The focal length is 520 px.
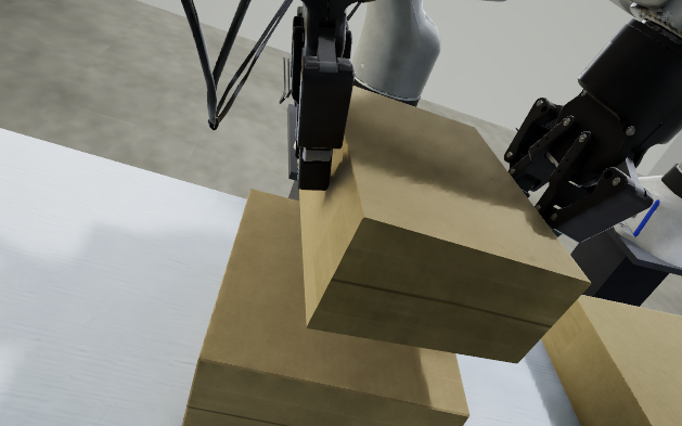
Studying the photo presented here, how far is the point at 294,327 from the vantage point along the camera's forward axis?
1.275ft

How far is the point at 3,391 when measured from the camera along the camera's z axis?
38.0 cm

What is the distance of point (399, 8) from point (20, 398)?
55.5cm

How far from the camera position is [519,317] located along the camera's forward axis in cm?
32.2

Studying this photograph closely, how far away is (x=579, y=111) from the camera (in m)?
0.386

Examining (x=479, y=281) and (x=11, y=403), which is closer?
(x=479, y=281)

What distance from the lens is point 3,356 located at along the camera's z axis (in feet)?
1.318

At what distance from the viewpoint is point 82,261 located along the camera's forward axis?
504 millimetres

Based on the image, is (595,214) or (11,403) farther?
(11,403)

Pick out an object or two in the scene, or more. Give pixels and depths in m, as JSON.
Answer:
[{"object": "brown carton", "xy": [485, 282], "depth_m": 0.305}]

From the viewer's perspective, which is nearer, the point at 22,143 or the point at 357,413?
the point at 357,413

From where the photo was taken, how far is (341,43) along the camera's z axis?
0.944 ft

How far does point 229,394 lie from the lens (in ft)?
1.179

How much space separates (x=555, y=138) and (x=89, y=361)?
402 millimetres

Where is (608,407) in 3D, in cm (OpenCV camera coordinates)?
(26.4, 19.1, 52.3)

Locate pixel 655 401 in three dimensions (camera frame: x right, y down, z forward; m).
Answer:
(0.297, 0.178, 0.500)

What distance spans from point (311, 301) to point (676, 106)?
256 millimetres

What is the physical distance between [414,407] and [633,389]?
0.271 metres
